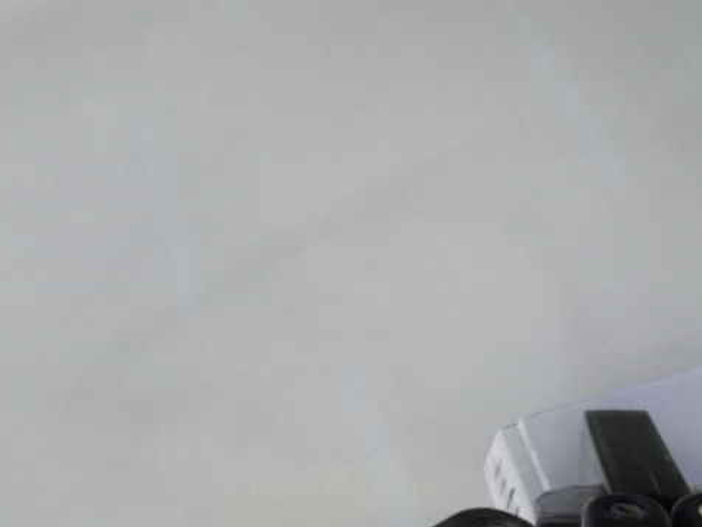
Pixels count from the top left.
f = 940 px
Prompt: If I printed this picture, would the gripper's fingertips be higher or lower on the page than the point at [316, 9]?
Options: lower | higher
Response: lower

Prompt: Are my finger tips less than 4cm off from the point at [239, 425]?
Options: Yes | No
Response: No

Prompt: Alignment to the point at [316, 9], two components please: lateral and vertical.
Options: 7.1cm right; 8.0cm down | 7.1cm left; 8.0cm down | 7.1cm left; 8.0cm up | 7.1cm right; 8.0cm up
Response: 7.1cm left; 8.0cm up

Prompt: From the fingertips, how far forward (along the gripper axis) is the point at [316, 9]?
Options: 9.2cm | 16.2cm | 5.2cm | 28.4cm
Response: 16.2cm

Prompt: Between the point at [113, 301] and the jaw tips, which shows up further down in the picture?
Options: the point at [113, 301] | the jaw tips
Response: the jaw tips

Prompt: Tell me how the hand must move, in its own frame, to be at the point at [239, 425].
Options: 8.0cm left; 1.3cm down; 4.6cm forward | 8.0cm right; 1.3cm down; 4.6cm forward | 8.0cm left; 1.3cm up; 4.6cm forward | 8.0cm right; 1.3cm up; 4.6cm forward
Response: 8.0cm left; 1.3cm down; 4.6cm forward

